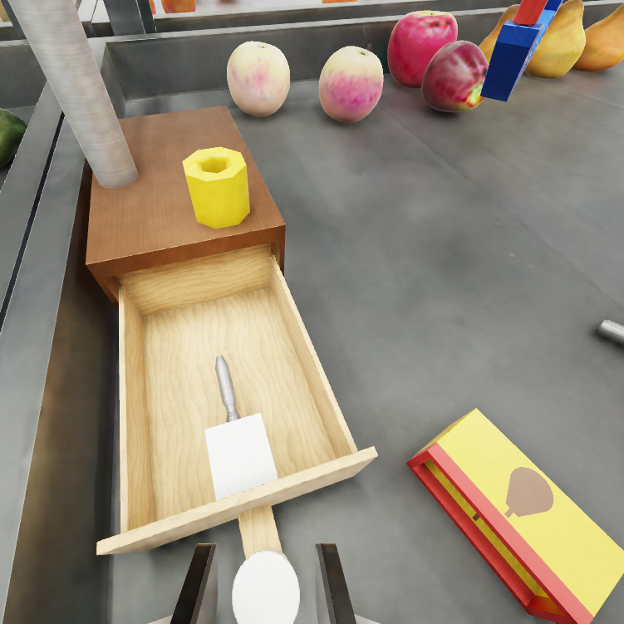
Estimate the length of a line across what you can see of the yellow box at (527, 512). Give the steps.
Actual size ≈ 4.9 cm
Edge pixels: (482, 558), (555, 485)
Size in pixels = √((555 - 482)² + (558 - 485)²) = 103 px
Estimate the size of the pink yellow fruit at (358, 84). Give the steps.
Actual size ≈ 7.9 cm
Edge pixels: (319, 84), (383, 84)
Size in pixels = 383 - 319 = 64 px
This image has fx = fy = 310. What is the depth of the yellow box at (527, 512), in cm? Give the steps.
Depth = focal length · actual size / size in pixels = 310 · 4.9 / 103 = 14.7 cm
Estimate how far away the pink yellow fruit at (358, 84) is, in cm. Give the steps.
Depth = focal length · actual size / size in pixels = 310 · 7.9 / 64 = 38.3 cm
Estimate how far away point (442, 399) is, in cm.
20.1
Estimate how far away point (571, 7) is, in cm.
46.7
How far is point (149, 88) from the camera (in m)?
0.474
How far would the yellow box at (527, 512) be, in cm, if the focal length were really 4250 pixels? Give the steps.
Depth = focal length · actual size / size in pixels = 4250 · 4.9 / 103 = 202.2 cm
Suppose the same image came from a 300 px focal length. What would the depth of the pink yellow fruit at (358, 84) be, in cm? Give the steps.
Depth = focal length · actual size / size in pixels = 300 · 7.9 / 64 = 37.0 cm
